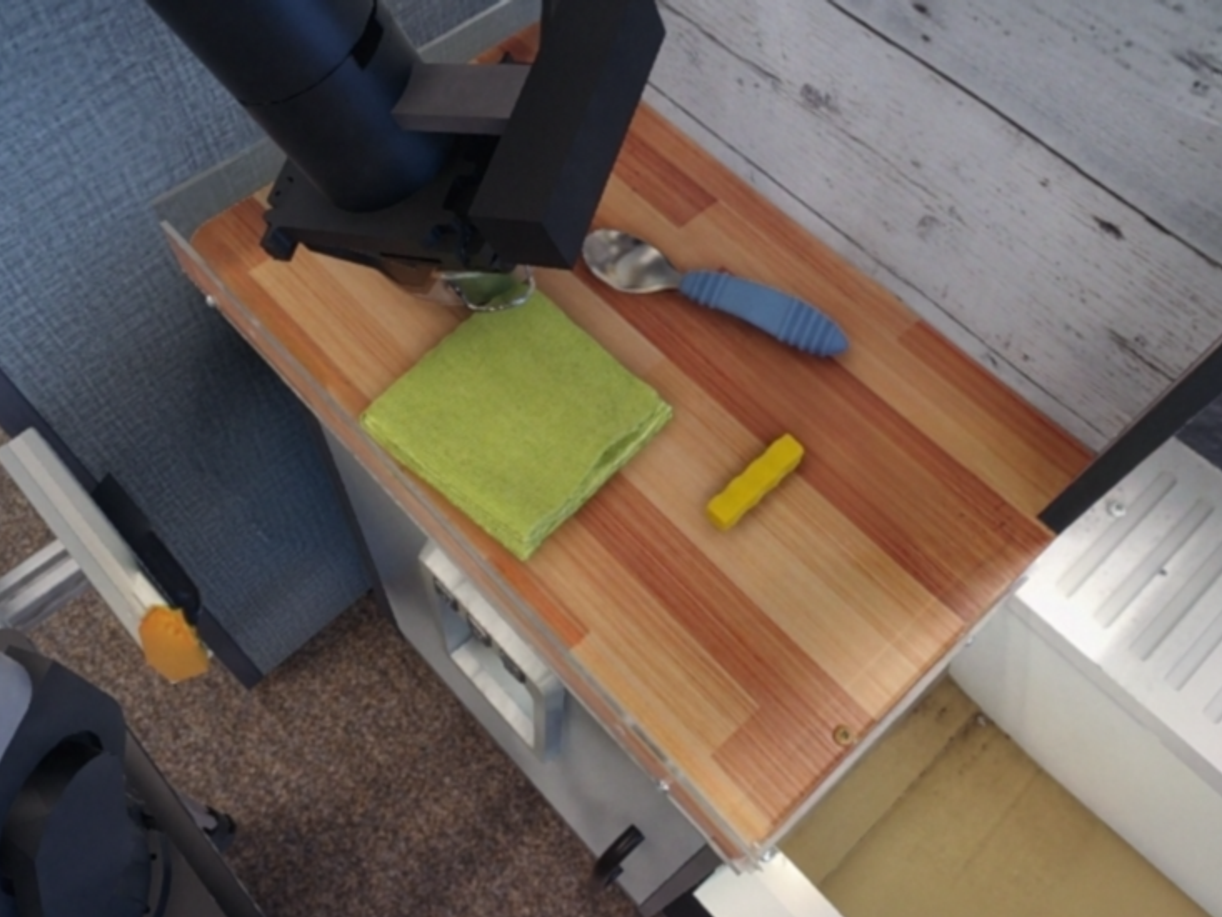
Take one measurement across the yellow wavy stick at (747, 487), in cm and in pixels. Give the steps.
Physical span ≈ 5.3 cm
Endpoints: (711, 521), (798, 442)
Span in pixels = √((798 − 711)² + (521 − 442)²) = 118 px
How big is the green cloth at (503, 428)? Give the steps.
Physical span ≈ 10.2 cm
Endpoints: (440, 492), (593, 339)
Span in pixels = √((593 − 440)² + (492 − 339)²) = 216 px
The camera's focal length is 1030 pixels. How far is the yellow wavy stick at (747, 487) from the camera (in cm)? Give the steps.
Depth = focal length × physical span ÷ span in pixels = 1030 × 5.3 ÷ 118 = 46.3 cm
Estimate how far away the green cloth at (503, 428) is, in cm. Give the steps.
Depth = focal length × physical span ÷ span in pixels = 1030 × 10.2 ÷ 216 = 48.6 cm
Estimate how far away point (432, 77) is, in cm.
32.9
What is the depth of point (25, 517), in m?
1.014
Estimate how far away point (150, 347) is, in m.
0.588
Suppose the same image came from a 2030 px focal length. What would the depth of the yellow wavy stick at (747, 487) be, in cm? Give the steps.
Depth = focal length × physical span ÷ span in pixels = 2030 × 5.3 ÷ 118 = 91.2 cm
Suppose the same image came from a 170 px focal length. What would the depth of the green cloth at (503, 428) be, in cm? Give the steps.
Depth = focal length × physical span ÷ span in pixels = 170 × 10.2 ÷ 216 = 8.0 cm
